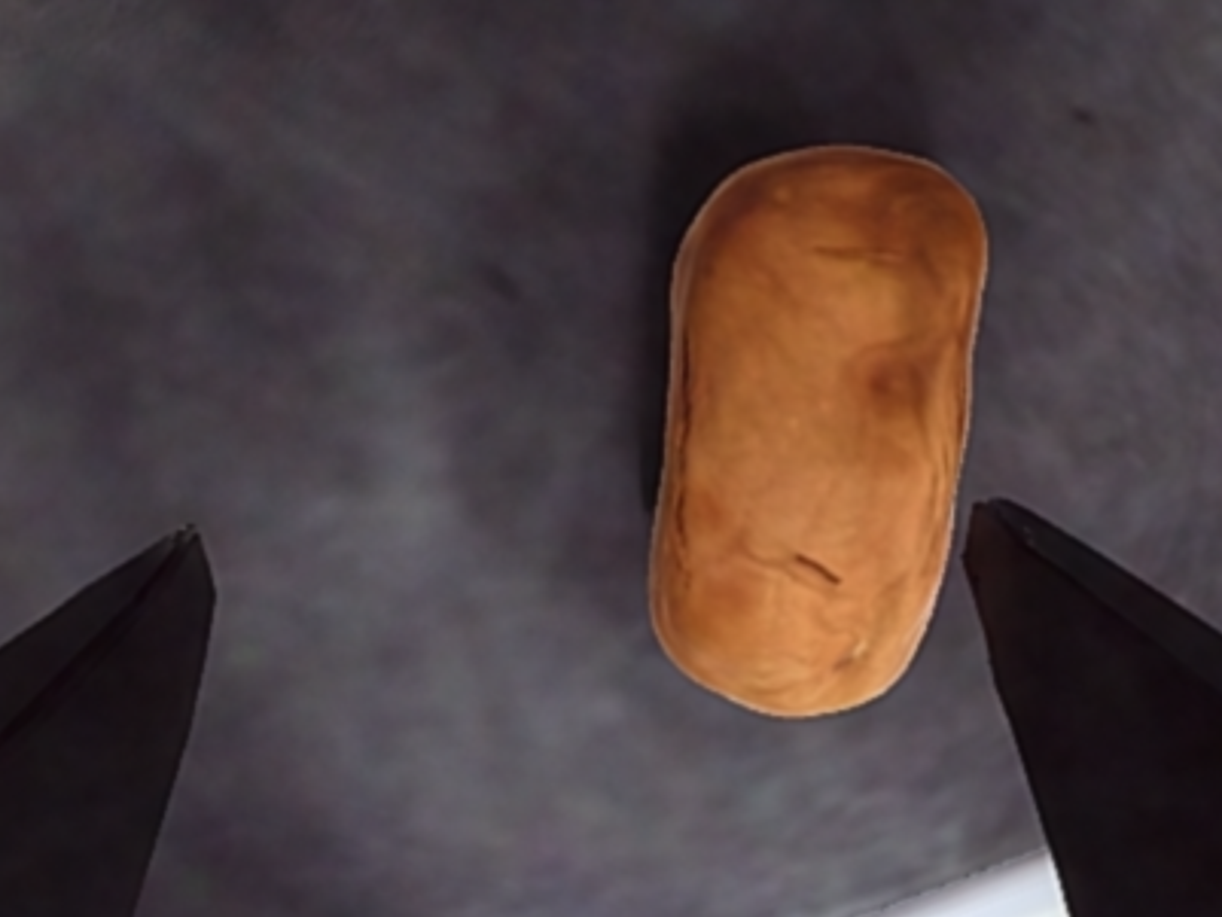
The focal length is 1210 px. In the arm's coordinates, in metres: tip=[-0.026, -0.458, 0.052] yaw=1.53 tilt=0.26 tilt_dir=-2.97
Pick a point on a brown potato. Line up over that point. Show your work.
Brown potato: pixel (757, 455)
Spot straight below the gripper: (621, 386)
Gap right in the picture ≈ 0.021 m
Gap up in the picture ≈ 0.001 m
Picture right, in the arm's axes = (cos(yaw), sin(yaw)) = (cos(1.53), sin(1.53)) = (0.041, 0.999)
Picture up, in the arm's axes = (-sin(yaw), cos(yaw)) = (-0.999, 0.041)
Move = gap right × picture right + gap up × picture up = 0.021 × (0.041, 0.999) + 0.001 × (-0.999, 0.041) = (0.000, 0.021) m
Target = tip + move = (-0.026, -0.458) + (0.000, 0.021) = (-0.026, -0.437) m
Length of the move = √(0.000² + 0.021²) = 0.021 m
Lined up to begin with (within 0.02 m)? 0.021 ≥ 0.02, so no
